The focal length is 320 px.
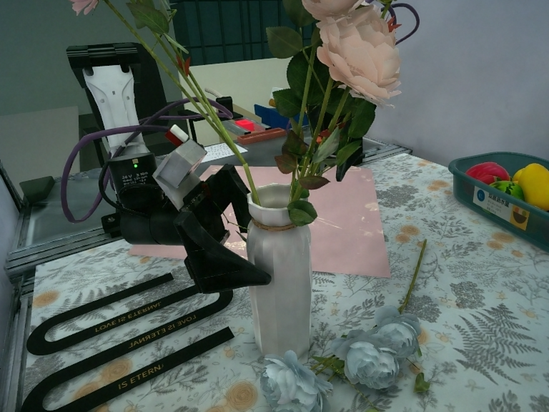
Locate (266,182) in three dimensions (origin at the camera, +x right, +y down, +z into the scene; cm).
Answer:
(-2.5, -7.2, 97.1)

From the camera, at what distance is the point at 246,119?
1.521m

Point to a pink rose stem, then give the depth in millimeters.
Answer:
[159, 18], 282 millimeters

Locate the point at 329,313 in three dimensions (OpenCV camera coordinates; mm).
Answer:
(88, 174, 523)

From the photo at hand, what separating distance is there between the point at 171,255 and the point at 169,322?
18.0 centimetres

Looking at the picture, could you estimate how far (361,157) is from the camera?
1.072 m

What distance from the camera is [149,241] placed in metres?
0.420

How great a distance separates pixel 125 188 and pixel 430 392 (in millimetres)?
454

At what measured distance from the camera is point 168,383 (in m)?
0.431

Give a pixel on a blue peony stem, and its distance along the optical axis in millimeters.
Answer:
(365, 357), 382 millimeters

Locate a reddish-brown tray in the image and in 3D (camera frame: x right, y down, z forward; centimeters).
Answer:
(268, 133), at (-2.5, -30.1, 134.2)

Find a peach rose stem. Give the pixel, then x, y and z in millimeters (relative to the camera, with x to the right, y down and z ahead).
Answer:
(334, 61), at (38, -93, 209)

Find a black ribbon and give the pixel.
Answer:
(73, 370)

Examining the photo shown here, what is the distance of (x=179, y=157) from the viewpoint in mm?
334

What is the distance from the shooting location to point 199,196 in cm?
38.7

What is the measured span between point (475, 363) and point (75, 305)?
2.071 feet

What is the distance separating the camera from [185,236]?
0.339 m

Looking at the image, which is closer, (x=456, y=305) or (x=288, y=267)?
(x=288, y=267)

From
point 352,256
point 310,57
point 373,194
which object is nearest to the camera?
point 310,57

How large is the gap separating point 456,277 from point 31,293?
2.599 ft

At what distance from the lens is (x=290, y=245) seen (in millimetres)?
360

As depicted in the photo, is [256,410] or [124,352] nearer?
[256,410]
